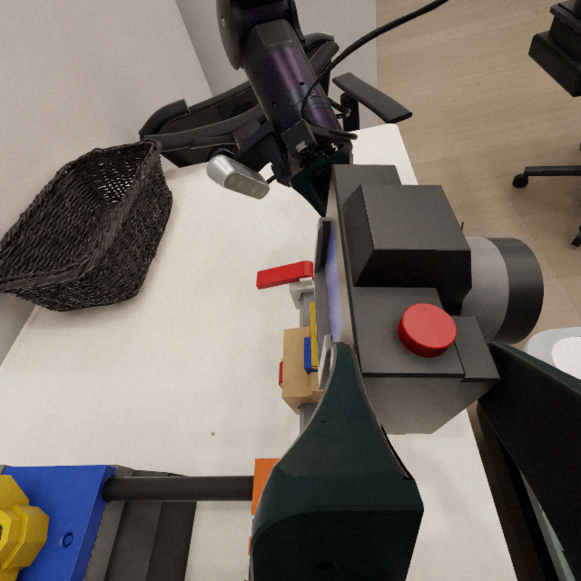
Is it more than 700 mm from the camera to pixel 16,179? (yes/no) no
How far is the black basket seen at 149,189 away from the clamp seen at 300,283? around 359 mm
How much depth separates the rod seen at 178,493 from the black basket seen at 149,189? around 278 mm
What's the length of the vector from the rod seen at 178,493 to pixel 86,65? around 837 mm
Estimate the camera's range to pixel 107,41. around 758 mm
